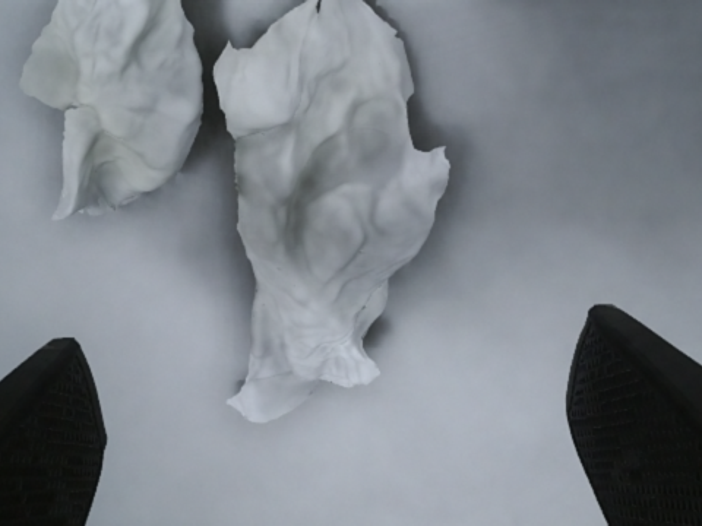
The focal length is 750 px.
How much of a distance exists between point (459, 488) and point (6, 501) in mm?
140

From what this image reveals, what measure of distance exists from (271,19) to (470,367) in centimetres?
9.6

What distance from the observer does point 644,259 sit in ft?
0.58

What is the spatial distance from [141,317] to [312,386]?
43 mm

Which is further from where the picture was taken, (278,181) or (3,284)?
(3,284)

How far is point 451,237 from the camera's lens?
0.559 feet

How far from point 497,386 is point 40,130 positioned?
0.12m

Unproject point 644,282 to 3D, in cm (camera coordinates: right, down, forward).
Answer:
(7.1, 0.5, 17.9)

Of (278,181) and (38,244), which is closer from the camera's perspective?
(278,181)

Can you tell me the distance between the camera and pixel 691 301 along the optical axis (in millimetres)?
182

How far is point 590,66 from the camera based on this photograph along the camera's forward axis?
0.15 metres

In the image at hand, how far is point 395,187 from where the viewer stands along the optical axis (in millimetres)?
140

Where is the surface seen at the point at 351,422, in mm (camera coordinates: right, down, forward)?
(0, 41, 194)

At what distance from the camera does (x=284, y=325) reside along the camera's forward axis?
0.534 feet

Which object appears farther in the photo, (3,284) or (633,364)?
(3,284)

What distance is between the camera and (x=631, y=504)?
0.10 meters

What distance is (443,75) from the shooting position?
0.15 meters
